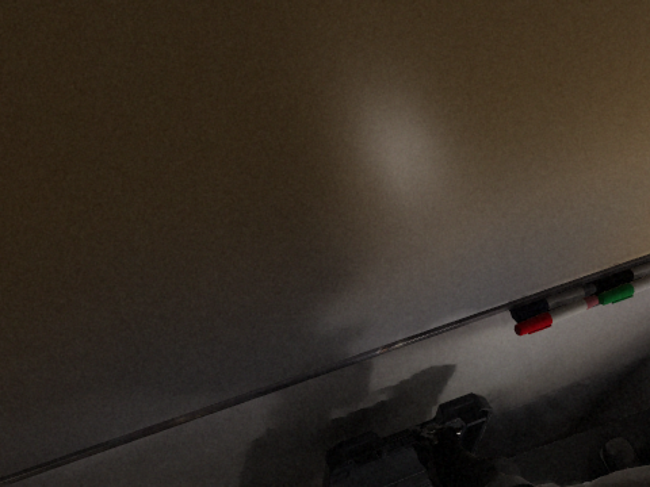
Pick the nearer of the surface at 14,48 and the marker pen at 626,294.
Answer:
the surface at 14,48
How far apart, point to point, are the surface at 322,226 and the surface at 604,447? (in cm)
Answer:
89.8 centimetres
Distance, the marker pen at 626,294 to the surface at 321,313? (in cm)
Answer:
46.3 centimetres
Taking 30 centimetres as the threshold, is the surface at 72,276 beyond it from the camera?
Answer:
yes
